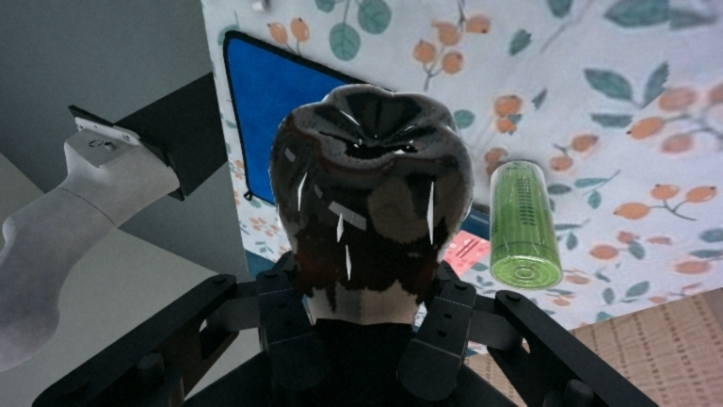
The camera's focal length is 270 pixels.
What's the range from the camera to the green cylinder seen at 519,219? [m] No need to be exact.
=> 0.24 meters
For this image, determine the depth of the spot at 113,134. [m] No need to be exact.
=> 0.53 meters
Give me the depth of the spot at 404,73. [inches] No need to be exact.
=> 11 inches
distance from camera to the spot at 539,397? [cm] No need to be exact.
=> 8 centimeters
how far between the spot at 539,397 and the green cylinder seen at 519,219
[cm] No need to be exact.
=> 19 centimeters
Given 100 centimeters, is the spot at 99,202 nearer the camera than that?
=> yes
